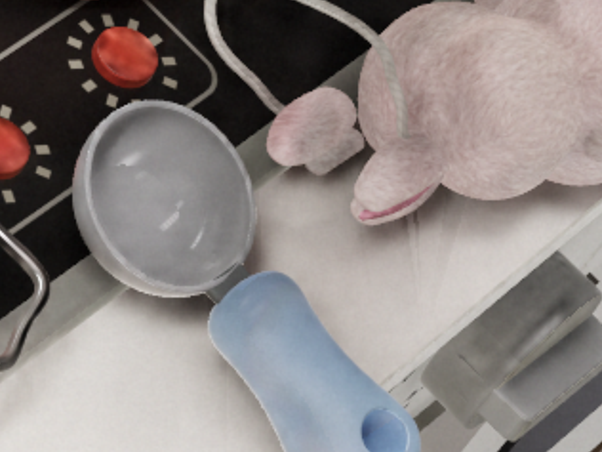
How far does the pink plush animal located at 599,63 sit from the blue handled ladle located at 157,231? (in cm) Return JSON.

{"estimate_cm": 9.2}

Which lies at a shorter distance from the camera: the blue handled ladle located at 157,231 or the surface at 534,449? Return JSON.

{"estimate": "blue handled ladle located at 157,231"}

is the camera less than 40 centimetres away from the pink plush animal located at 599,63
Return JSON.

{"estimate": false}

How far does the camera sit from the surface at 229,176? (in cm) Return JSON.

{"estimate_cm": 77.1}

